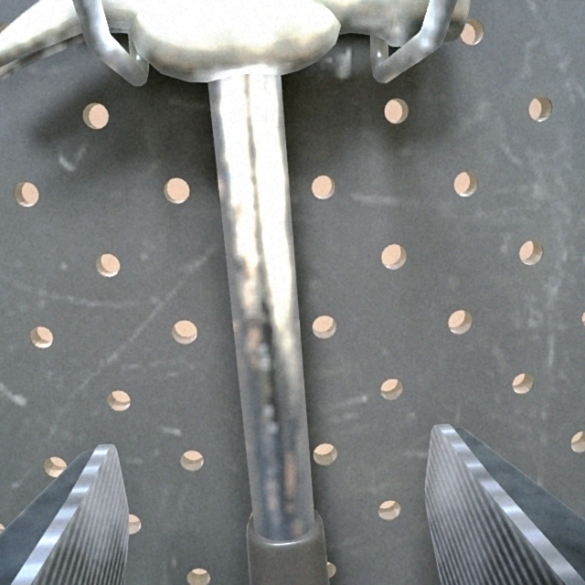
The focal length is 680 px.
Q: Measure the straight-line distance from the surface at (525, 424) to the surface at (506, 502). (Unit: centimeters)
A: About 6.4 centimeters
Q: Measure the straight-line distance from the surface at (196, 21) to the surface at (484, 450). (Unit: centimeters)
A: About 6.8 centimeters
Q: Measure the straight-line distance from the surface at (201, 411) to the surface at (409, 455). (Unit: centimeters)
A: About 4.1 centimeters
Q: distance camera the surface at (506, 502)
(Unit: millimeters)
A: About 72 millimeters
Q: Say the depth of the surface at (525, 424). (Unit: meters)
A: About 0.132 meters
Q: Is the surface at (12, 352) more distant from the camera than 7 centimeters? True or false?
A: True
